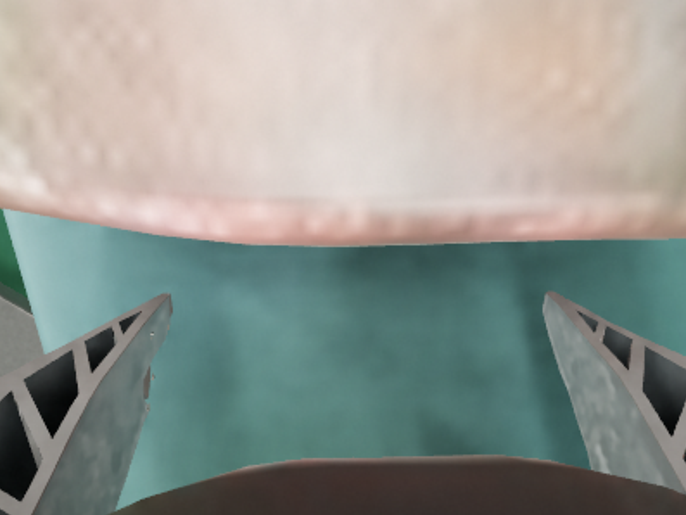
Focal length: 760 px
[request] Compute the depth of the spot at (x=75, y=391) in camera coordinates. In metres, please. Digits only.
[reply] 0.128
[request] Give me the depth of the spot at (x=107, y=18). In metres, please. Digits only.
[reply] 0.121
[request] Taking depth into account, what's the distance between the spot at (x=531, y=234) and the spot at (x=538, y=211) (metres)? Digits only.
[reply] 0.005
